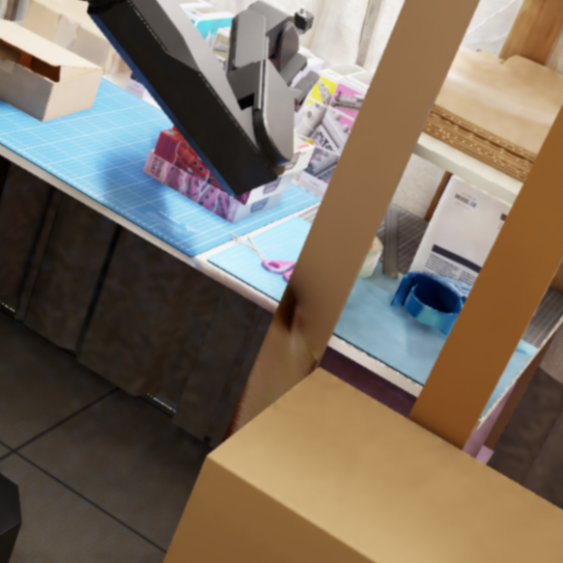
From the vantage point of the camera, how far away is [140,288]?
8.272 ft

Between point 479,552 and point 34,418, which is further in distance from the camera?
point 34,418

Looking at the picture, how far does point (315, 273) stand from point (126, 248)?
3.191ft

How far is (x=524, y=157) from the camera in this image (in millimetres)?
1520

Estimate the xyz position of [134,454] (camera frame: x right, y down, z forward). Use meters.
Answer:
(-0.312, 0.367, 2.521)

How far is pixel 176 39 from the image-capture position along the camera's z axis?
1.448 meters

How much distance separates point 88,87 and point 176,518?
89.2 centimetres

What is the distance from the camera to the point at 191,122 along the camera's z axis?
1519 mm

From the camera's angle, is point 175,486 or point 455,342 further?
point 175,486

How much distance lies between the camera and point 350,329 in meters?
1.676

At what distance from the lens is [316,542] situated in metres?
1.325

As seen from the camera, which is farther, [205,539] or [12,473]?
[12,473]

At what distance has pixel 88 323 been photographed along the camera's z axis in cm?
261.2

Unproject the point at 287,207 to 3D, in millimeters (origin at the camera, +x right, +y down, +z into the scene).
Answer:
(10, -125, 1998)

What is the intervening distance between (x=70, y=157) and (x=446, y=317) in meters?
0.631

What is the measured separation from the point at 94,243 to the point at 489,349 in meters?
1.236

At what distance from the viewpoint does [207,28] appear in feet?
7.208
